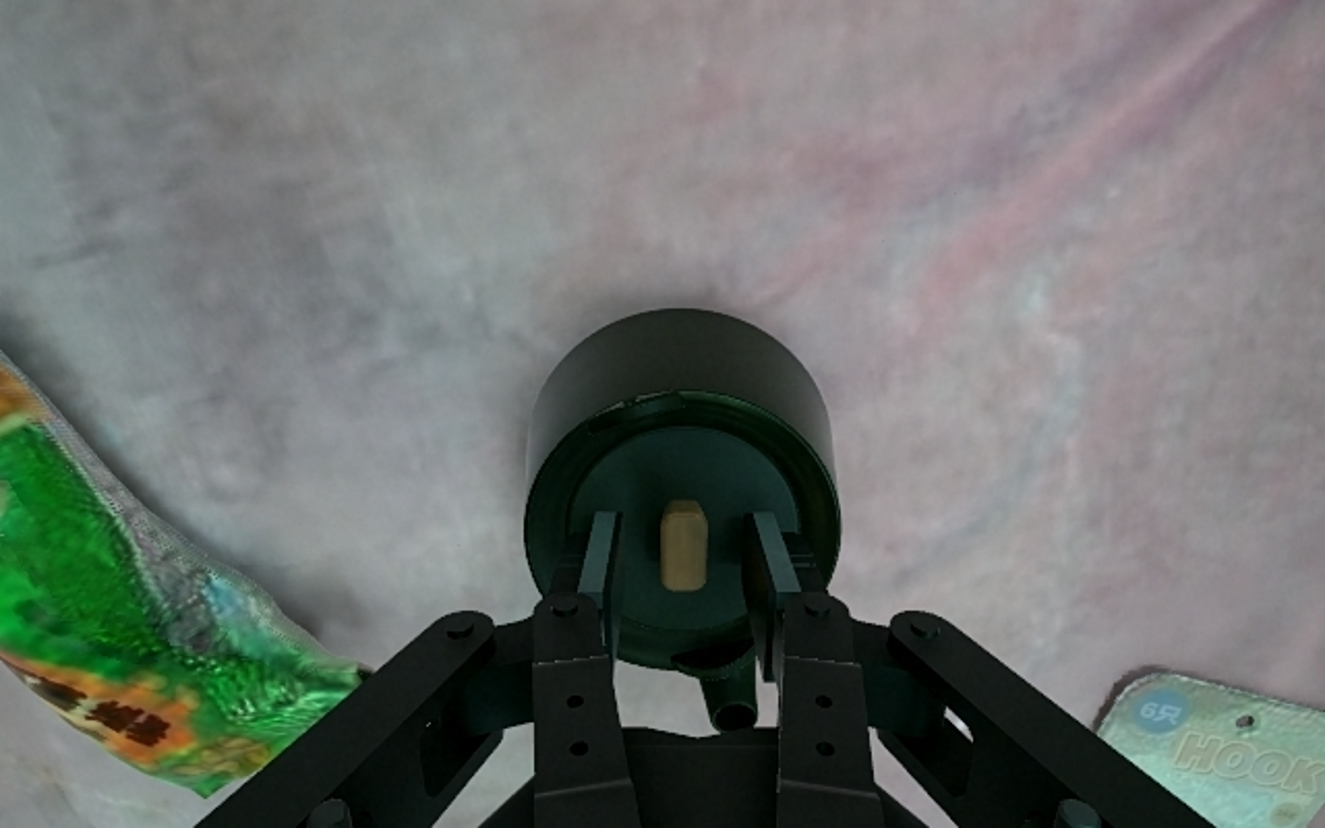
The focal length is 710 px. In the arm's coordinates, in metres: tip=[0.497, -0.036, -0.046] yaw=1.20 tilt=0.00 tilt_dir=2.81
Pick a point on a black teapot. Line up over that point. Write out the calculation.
Black teapot: at (750, 369)
Where the gripper would land: (683, 538)
Error right in the image ≈ 0.018 m
Error up in the image ≈ 0.040 m
Image right, in the arm's axes = (cos(yaw), sin(yaw)) = (cos(1.20), sin(1.20)) = (0.362, 0.932)
Image up, in the arm's axes = (-sin(yaw), cos(yaw)) = (-0.932, 0.362)
Move = error right * image right + error up * image up = 0.018 * (0.362, 0.932) + 0.040 * (-0.932, 0.362) = (-0.031, 0.031) m
Target = tip + move = (0.497, -0.036) + (-0.031, 0.031) = (0.466, -0.005) m
Distance to move = sqrt((-0.031)^2 + 0.031^2) = 0.044 m
Lined up before the move (within 0.02 m)? 0.044 >= 0.02, so no
